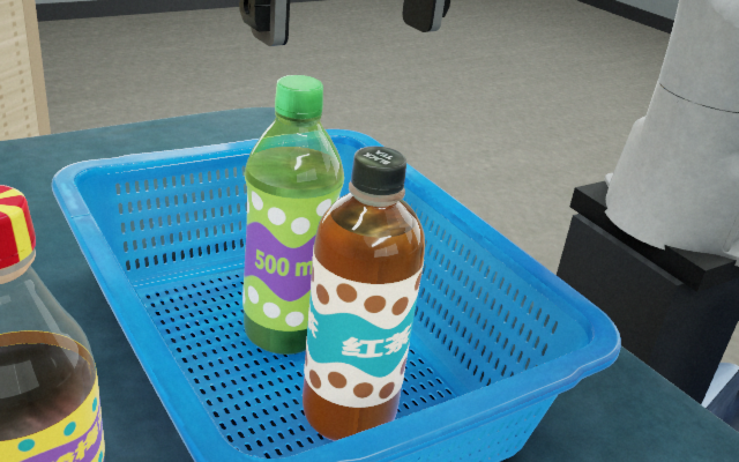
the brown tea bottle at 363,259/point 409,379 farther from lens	point 409,379
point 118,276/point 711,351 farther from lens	point 711,351
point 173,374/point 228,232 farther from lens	point 228,232
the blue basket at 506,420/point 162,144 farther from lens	point 162,144
